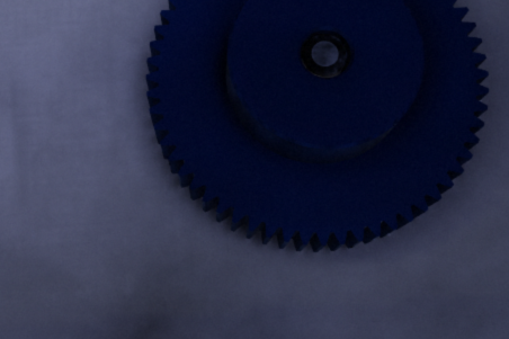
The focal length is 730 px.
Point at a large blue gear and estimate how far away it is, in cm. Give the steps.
Location: (323, 162)
Opposite edges: (148, 90), (488, 90)
Span in pixels = 488 - 148 = 340 px
True span: about 6.1 cm
Distance from the camera = focal length * true span / span in pixels = 730 * 6.1 / 340 = 13.1 cm
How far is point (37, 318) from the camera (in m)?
0.13
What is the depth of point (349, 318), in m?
0.13
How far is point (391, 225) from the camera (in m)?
0.13
